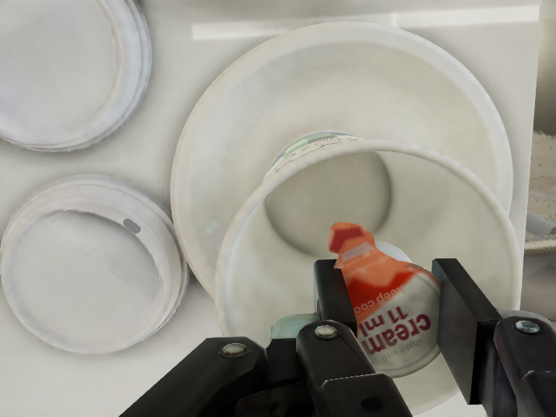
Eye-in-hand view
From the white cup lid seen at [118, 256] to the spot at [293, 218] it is 3.2 inches.
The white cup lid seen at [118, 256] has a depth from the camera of 10.9 inches.
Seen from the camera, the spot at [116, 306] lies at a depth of 11.1 inches.
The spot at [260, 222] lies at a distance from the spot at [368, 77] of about 3.1 inches.
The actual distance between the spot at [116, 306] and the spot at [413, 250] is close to 5.3 inches.
